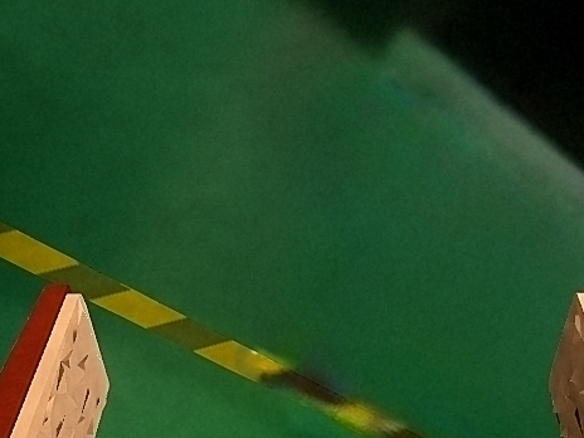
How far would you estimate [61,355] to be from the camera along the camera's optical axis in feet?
0.344

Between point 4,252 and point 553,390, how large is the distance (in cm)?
100.2

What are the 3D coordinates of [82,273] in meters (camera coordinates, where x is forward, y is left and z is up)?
(1.052, 0.295, -0.079)

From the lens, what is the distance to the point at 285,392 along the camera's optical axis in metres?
1.172

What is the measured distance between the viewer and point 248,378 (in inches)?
45.32

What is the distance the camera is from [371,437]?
1231 mm

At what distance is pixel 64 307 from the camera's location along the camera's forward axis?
11.2 cm

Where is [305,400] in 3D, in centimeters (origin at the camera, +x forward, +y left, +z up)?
(118.4, -2.1, -29.8)

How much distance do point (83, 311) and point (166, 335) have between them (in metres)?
1.015

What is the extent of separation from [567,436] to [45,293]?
84 mm

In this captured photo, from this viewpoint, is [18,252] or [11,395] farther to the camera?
[18,252]

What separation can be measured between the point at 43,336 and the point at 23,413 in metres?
0.013

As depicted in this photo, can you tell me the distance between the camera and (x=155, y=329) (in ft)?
3.599

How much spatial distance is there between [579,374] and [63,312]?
0.078 metres

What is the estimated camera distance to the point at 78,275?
3.450ft

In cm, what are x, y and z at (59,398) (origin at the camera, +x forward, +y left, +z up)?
(10.4, 3.3, -2.5)

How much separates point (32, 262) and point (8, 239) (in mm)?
43

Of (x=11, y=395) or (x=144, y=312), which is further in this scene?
(x=144, y=312)

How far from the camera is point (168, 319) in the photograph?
3.599ft

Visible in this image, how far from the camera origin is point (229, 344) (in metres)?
1.129
